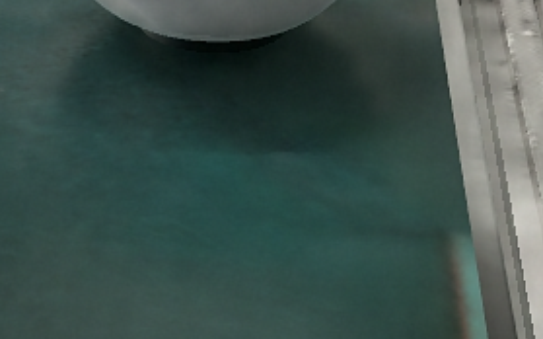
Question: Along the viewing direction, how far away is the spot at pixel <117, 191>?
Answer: 398 mm

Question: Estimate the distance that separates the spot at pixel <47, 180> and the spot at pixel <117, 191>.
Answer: 21 mm

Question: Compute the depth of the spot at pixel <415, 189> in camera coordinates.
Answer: 404 mm

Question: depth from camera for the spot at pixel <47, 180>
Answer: 402 mm

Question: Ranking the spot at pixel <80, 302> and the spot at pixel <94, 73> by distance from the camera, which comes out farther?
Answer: the spot at pixel <94, 73>

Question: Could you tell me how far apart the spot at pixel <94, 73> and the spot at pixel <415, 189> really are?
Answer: 118 mm

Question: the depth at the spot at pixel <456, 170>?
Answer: 414 mm

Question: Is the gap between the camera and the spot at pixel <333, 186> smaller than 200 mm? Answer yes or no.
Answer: no

